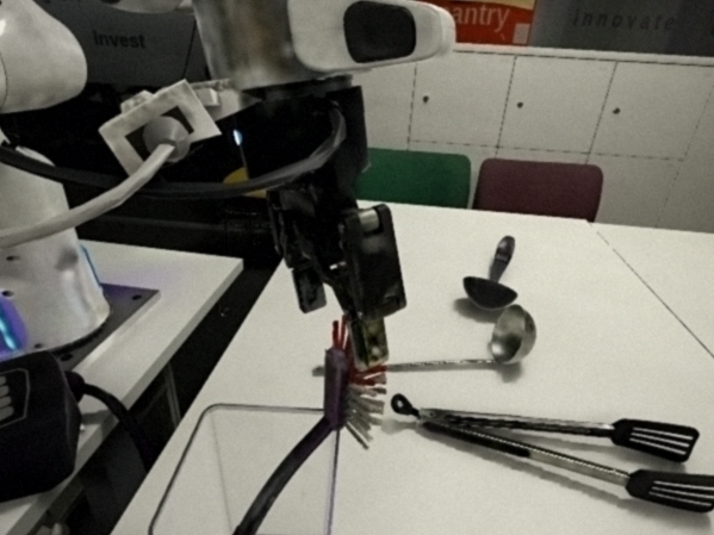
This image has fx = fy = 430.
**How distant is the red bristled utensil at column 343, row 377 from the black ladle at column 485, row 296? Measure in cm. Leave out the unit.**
47.8

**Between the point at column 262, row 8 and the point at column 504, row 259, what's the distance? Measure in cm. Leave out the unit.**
77.1

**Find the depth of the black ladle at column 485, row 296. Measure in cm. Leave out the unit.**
71.8

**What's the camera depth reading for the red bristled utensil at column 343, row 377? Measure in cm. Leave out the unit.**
29.8

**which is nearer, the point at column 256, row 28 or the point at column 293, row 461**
point at column 256, row 28

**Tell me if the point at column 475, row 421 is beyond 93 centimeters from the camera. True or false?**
false

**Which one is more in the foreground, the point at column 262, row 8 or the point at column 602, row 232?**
point at column 262, row 8

